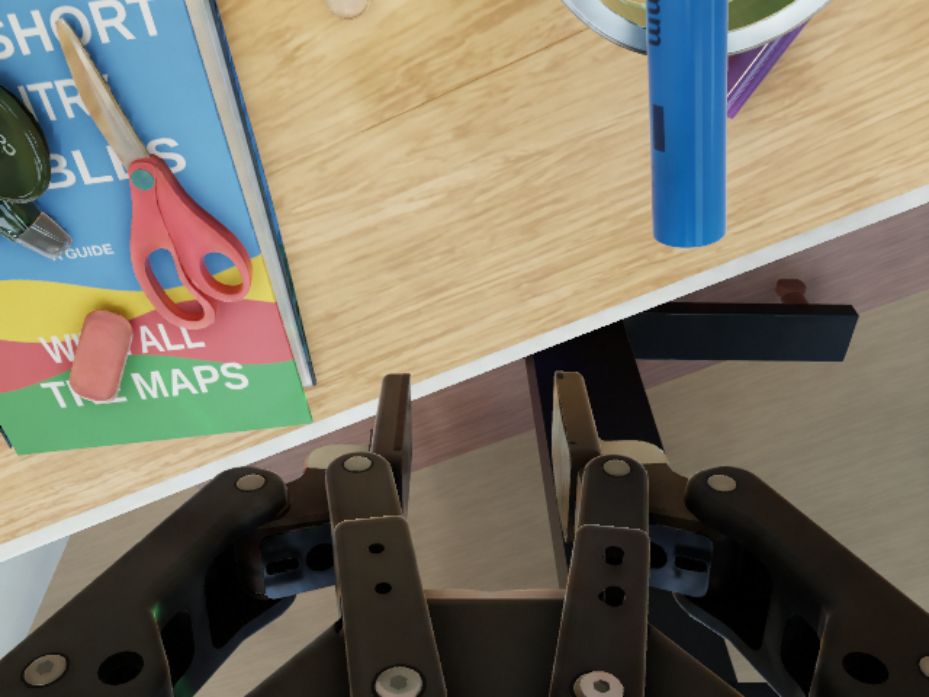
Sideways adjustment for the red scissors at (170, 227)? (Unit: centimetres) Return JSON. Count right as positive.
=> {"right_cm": -12.7}
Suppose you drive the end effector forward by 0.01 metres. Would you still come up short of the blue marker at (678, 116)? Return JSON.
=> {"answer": true}
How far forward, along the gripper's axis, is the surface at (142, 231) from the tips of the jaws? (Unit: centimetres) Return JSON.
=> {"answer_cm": 17.6}
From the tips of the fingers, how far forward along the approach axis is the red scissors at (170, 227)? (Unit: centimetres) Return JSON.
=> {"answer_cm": 17.6}
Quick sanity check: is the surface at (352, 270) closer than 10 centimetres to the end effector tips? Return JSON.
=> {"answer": false}
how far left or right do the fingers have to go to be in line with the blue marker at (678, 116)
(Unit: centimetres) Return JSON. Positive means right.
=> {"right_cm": 4.5}
